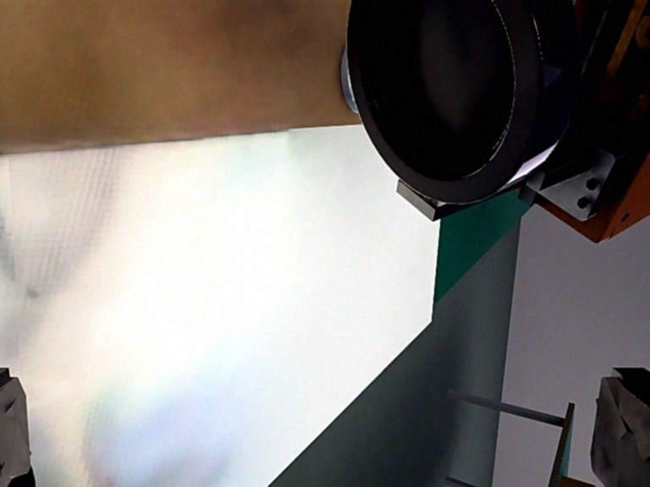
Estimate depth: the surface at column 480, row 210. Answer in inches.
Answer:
~26.8 in
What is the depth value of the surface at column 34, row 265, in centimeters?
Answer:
~17.4 cm
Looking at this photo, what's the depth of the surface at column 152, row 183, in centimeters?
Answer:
~21.3 cm
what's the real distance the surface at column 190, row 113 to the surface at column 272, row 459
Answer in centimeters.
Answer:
~21.0 cm
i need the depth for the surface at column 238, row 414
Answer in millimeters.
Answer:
~279 mm
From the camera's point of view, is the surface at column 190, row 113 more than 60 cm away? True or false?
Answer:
False
